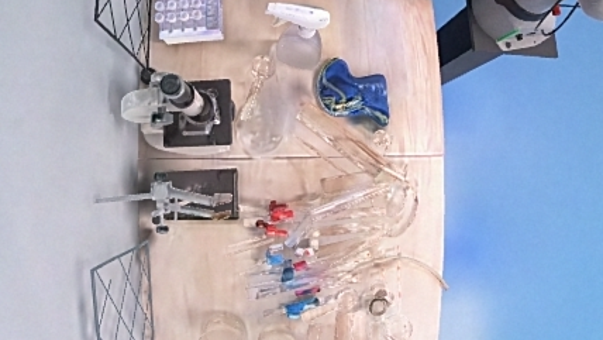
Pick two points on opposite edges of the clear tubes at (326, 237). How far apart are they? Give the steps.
Real size: about 17.8 cm
Opposite edges: (317, 194), (338, 287)
Apparent size = sqrt((338 - 317)^2 + (287 - 194)^2) = 95 px
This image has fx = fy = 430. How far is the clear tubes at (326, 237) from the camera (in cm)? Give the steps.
Depth = focal length * real size / apparent size = 430 * 17.8 / 95 = 80.6 cm
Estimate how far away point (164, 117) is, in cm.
55.7
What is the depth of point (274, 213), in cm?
73.3
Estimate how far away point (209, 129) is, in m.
0.695
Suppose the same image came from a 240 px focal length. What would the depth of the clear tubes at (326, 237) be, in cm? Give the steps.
Depth = focal length * real size / apparent size = 240 * 17.8 / 95 = 45.0 cm
